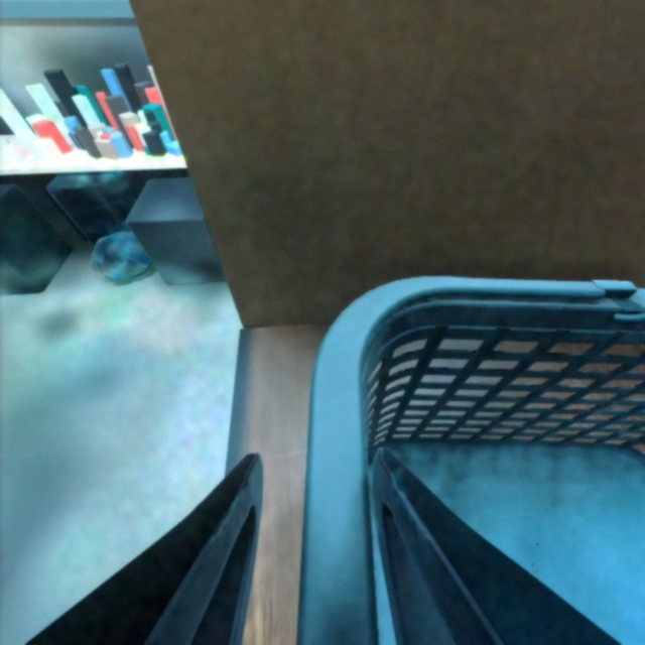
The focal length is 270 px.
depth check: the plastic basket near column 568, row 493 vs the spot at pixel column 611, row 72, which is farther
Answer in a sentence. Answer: Depth comparison of the plastic basket near column 568, row 493 and the spot at pixel column 611, row 72: the farther is the plastic basket near column 568, row 493.
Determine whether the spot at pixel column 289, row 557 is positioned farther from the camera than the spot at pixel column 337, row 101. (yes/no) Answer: yes
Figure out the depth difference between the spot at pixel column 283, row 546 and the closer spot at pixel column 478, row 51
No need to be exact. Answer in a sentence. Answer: The spot at pixel column 283, row 546 is farther from the camera than the spot at pixel column 478, row 51 by 9 cm.
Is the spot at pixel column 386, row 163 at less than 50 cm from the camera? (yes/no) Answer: yes
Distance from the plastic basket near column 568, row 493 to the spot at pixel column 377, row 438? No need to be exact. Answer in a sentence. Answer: Between the spot at pixel column 377, row 438 and the plastic basket near column 568, row 493, the distance is 23 cm.
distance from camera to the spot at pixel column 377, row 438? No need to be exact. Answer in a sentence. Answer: The spot at pixel column 377, row 438 appears at a camera distance of 30 cm.
